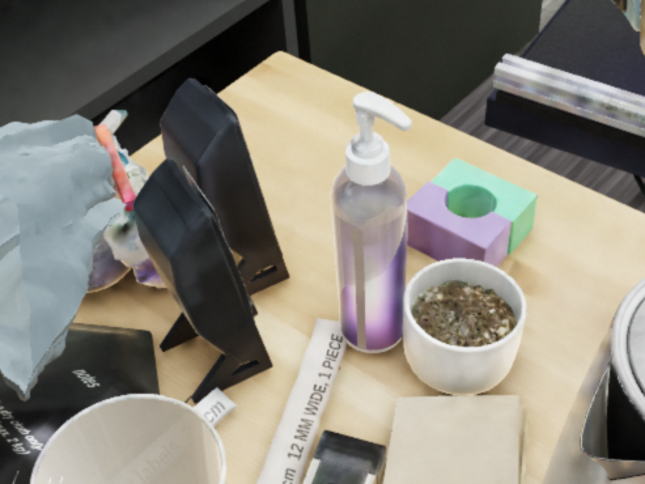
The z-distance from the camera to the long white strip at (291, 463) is 0.606 meters.
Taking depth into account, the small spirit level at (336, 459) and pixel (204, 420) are 0.128 meters apart.
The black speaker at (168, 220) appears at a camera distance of 0.558 meters.
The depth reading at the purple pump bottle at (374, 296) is 0.626 meters.
